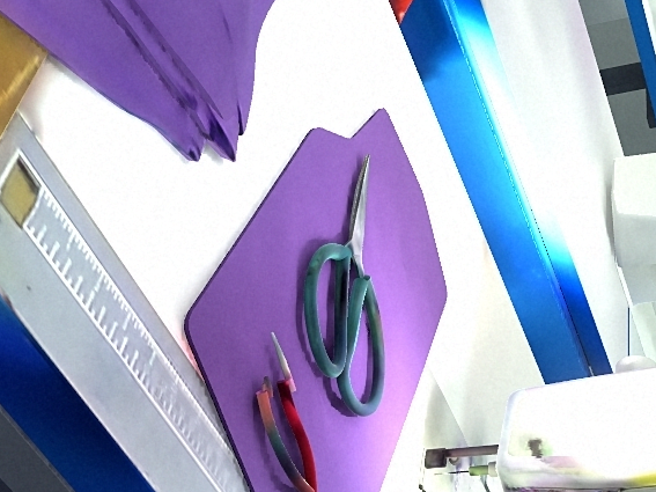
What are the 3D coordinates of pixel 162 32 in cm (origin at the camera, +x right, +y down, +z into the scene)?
(-7.8, -10.1, 57.0)

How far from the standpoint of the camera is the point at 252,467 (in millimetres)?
609

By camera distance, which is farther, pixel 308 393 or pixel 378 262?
pixel 378 262

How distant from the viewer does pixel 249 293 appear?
63.3 cm

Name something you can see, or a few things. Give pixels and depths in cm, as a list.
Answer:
- red thread snips [288,406]: 64.4 cm
- green handled scissors [338,371]: 70.1 cm

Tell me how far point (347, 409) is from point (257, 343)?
12.0 centimetres

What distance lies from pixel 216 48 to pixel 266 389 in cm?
17.6

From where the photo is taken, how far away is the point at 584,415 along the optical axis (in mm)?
789

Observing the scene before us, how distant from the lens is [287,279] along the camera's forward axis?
67.7 centimetres

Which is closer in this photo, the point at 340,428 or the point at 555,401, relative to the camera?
the point at 340,428

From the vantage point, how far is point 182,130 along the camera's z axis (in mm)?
590

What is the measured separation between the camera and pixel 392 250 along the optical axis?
84.9cm

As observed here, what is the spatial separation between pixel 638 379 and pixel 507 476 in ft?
0.354

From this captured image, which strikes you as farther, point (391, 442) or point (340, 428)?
point (391, 442)

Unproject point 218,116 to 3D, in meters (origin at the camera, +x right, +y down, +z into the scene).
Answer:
(-0.057, -0.067, 0.622)

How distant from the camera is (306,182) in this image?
725 millimetres

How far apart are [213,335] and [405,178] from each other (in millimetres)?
347

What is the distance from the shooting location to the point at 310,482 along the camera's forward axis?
2.147 feet
